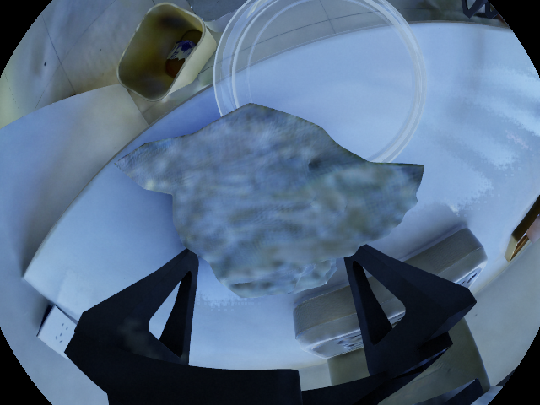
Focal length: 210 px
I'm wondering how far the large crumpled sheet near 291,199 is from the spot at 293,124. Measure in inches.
About 0.8 in.
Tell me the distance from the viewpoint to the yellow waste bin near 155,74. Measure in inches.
About 23.3 in.
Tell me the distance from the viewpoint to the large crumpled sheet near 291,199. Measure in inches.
About 2.2 in.
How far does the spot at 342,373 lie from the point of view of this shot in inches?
About 6.5 in.
